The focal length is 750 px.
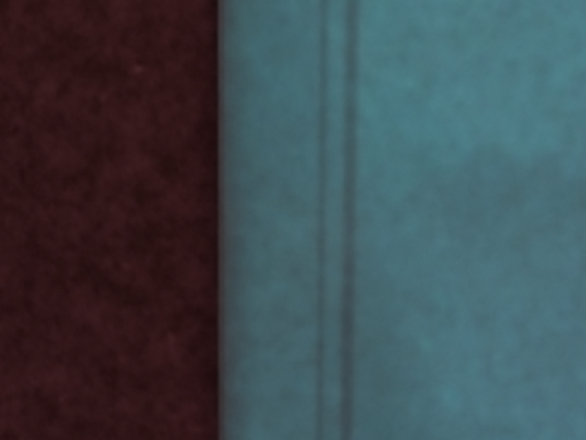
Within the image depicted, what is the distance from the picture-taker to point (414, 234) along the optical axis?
0.345 ft

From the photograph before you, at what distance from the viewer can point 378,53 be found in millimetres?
102

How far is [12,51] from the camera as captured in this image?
0.11m

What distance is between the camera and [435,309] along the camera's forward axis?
0.349 feet

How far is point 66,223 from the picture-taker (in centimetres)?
11.5

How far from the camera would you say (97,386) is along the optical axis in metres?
0.12

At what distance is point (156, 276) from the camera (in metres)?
0.11

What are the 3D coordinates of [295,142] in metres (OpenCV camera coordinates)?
(0.000, -0.011, 0.105)

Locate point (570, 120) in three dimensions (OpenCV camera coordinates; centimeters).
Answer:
(3.8, -1.4, 10.1)

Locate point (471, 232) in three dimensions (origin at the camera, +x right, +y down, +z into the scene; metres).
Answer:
(0.025, 0.002, 0.104)

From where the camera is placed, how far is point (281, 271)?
0.354 feet

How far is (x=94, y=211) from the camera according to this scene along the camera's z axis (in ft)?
0.37
